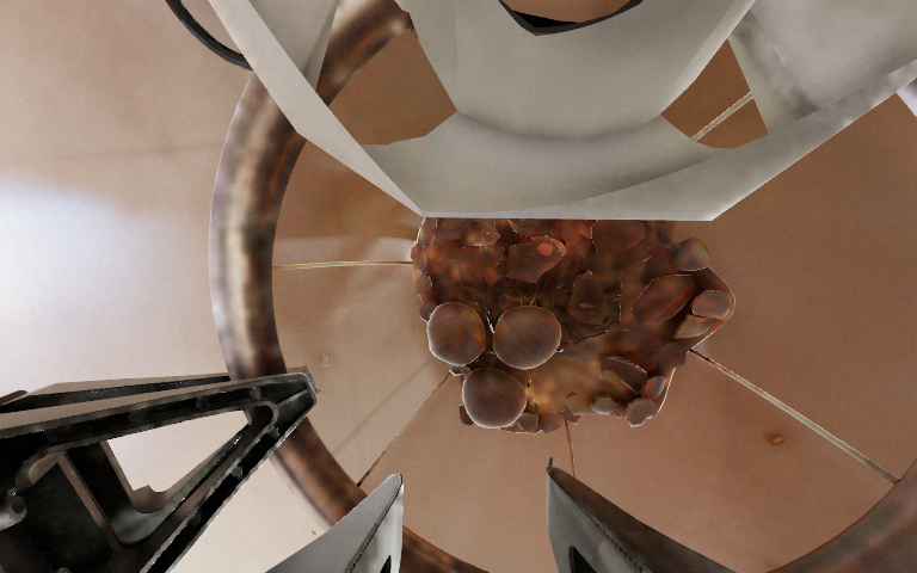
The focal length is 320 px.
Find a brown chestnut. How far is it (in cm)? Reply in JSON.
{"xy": [494, 392], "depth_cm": 13.4}
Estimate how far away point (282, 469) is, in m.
0.114
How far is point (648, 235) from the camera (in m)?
0.119
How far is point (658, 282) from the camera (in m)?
0.120
